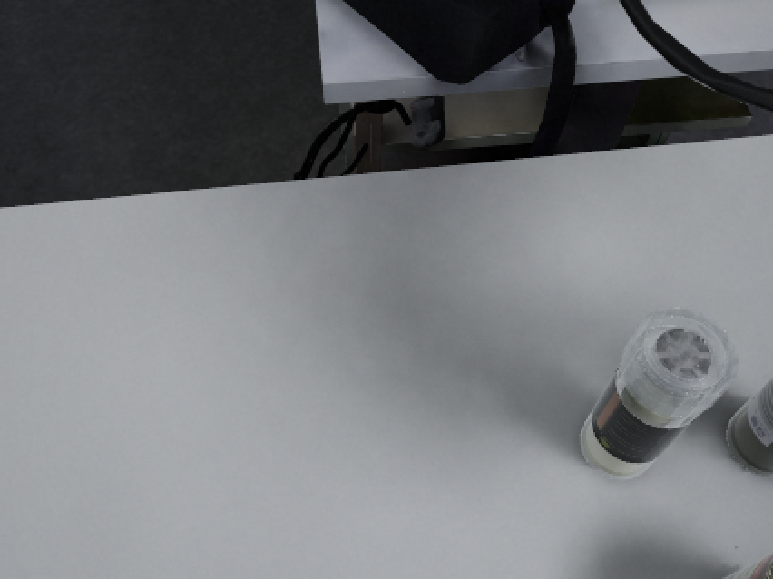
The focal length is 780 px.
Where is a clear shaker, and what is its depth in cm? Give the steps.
Pixel: (666, 394)
Opposite edges: (619, 363), (687, 425)
Span in the image = sqrt((687 - 619)^2 + (425 - 363)^2) = 92 px
Physical span ≈ 4.4 cm
Distance = focal length * physical span / span in the image = 780 * 4.4 / 92 = 37.3 cm
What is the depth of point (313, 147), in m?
0.756
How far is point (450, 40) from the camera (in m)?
0.589
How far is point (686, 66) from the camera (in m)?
0.221
